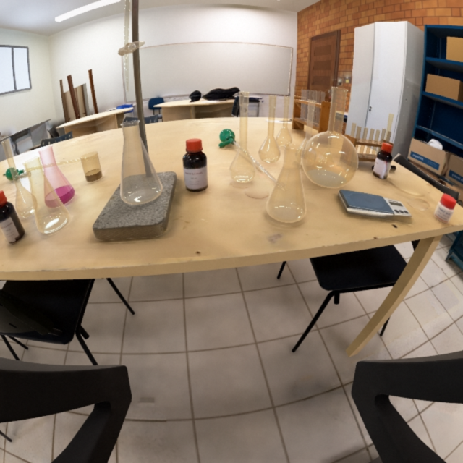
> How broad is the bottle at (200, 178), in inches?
1.8 inches.
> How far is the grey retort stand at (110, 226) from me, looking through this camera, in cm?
31.0 centimetres.
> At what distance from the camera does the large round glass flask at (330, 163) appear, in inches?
15.9 inches.
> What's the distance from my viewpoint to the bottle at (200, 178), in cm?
41.6 centimetres.
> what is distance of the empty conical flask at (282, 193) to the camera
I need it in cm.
32.6 centimetres.
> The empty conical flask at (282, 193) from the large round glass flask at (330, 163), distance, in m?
0.162 metres.
